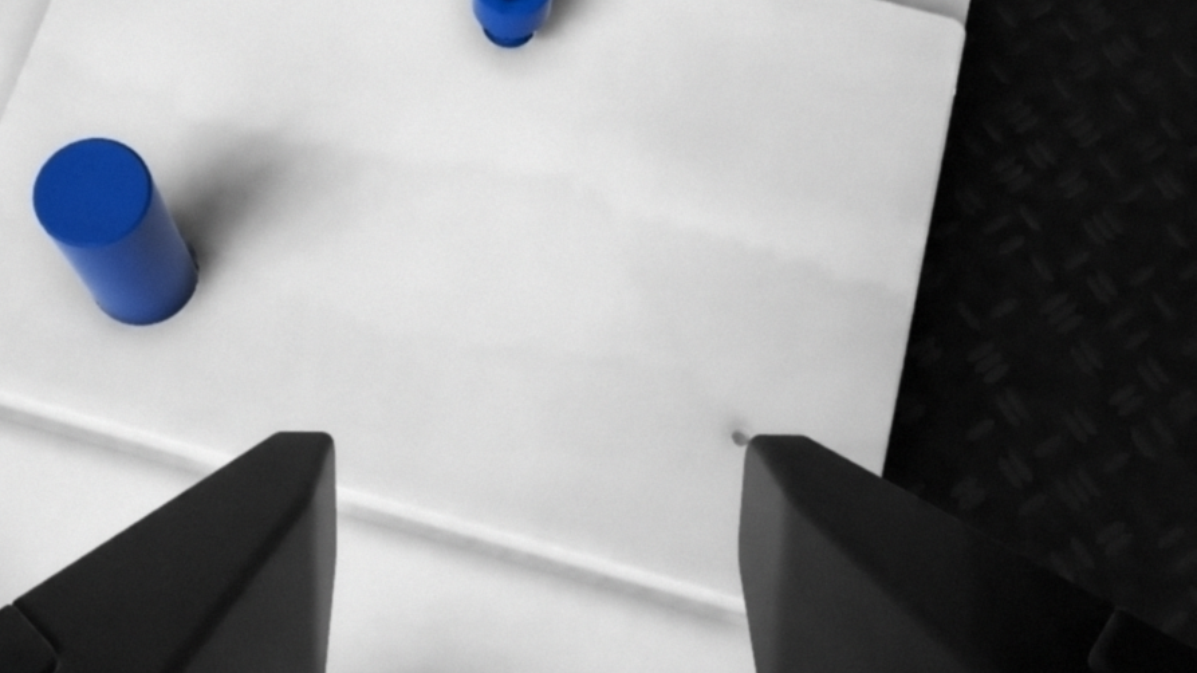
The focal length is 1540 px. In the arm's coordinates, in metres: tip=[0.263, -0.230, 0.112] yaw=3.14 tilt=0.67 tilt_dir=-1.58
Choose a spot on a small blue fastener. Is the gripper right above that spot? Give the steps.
Small blue fastener: pixel (506, 15)
Going straight down, the gripper lands at: (490, 653)
Offset right in the picture ≈ 0.001 m
Offset up in the picture ≈ 0.095 m
Picture right, in the arm's axes = (cos(yaw), sin(yaw)) = (cos(3.14), sin(3.14)) = (-1.000, 0.002)
Picture up, in the arm's axes = (-sin(yaw), cos(yaw)) = (-0.002, -1.000)
Move = offset right × picture right + offset up × picture up = 0.001 × (-1.000, 0.002) + 0.095 × (-0.002, -1.000) = (-0.001, -0.095) m
Target = tip + move = (0.263, -0.230) + (-0.001, -0.095) = (0.262, -0.325) m
Distance to move = √((-0.001)² + (-0.095)²) = 0.095 m
Lined up (within 0.02 m)? 0.095 ≥ 0.02, so no
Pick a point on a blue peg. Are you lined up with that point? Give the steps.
Blue peg: pixel (128, 231)
Going straight down, the gripper lands at: (490, 653)
Offset right in the picture ≈ -0.051 m
Offset up in the picture ≈ 0.051 m
Picture right, in the arm's axes = (cos(yaw), sin(yaw)) = (cos(3.14), sin(3.14)) = (-1.000, 0.002)
Picture up, in the arm's axes = (-sin(yaw), cos(yaw)) = (-0.002, -1.000)
Move = offset right × picture right + offset up × picture up = -0.051 × (-1.000, 0.002) + 0.051 × (-0.002, -1.000) = (0.051, -0.051) m
Target = tip + move = (0.263, -0.230) + (0.051, -0.051) = (0.314, -0.281) m
Distance to move = √(0.051² + (-0.051)²) = 0.072 m
Lined up (within 0.02 m)? 0.072 ≥ 0.02, so no
